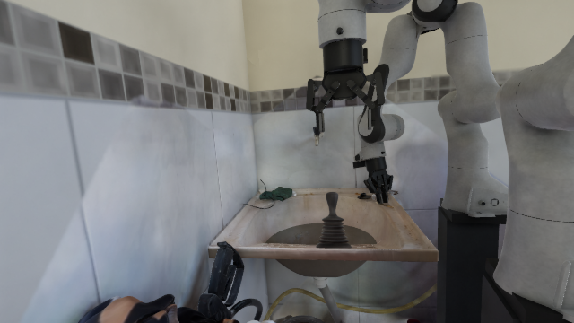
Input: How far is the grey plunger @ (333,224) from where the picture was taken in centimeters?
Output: 85.9 centimetres, roughly.
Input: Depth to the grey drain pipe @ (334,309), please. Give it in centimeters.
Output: Around 109.3 centimetres.
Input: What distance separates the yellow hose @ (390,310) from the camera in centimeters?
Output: 115.9 centimetres.
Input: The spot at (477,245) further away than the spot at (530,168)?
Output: Yes.
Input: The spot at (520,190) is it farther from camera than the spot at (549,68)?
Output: Yes.
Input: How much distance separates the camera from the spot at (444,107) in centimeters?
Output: 92.3 centimetres or so.
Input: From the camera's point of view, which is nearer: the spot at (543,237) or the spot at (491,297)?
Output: That would be the spot at (543,237).
